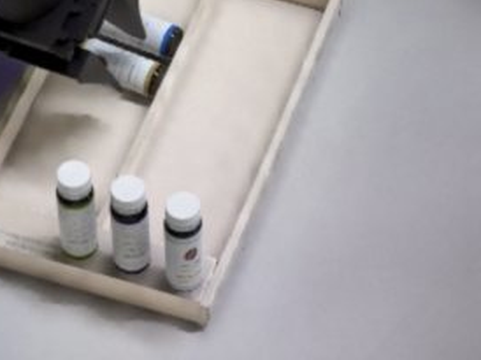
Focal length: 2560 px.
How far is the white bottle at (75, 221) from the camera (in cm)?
159.1
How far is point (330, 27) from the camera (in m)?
1.756
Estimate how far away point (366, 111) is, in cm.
172.7
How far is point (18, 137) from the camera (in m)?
1.730
